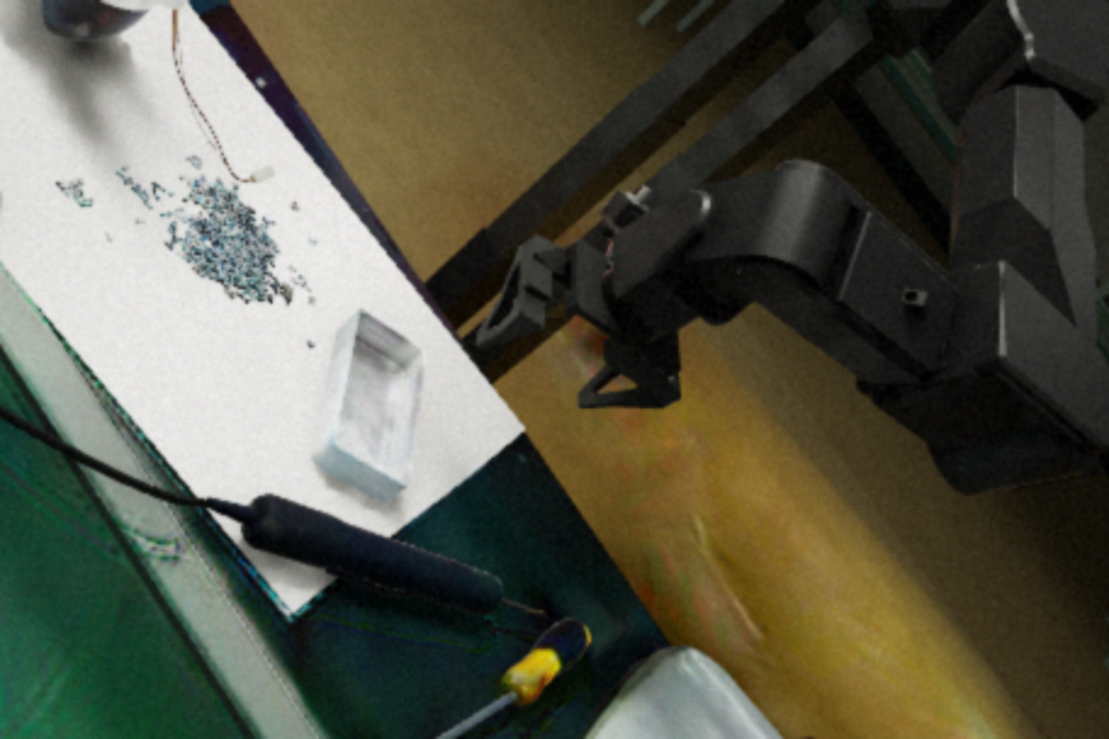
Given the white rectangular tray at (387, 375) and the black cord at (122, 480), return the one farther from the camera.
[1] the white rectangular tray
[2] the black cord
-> 1
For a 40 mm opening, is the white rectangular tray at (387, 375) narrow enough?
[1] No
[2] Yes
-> 1
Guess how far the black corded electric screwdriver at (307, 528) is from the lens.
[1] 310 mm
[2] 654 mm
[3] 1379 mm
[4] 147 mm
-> 2
